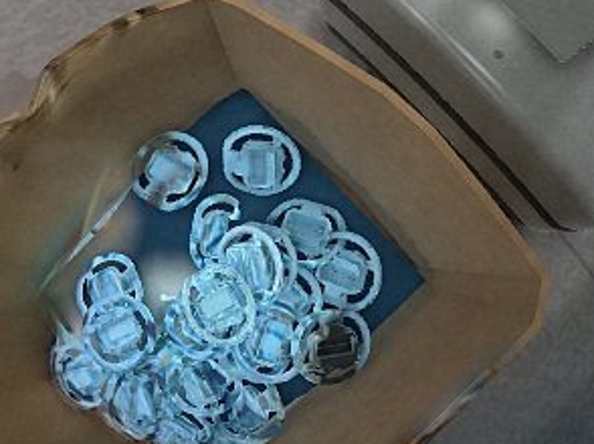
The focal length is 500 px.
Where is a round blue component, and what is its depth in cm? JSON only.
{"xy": [277, 344], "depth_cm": 63.1}
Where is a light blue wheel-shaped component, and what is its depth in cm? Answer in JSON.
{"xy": [245, 261], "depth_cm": 59.8}
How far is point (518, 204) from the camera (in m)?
0.687
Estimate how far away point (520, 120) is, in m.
0.521
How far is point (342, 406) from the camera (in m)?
0.566
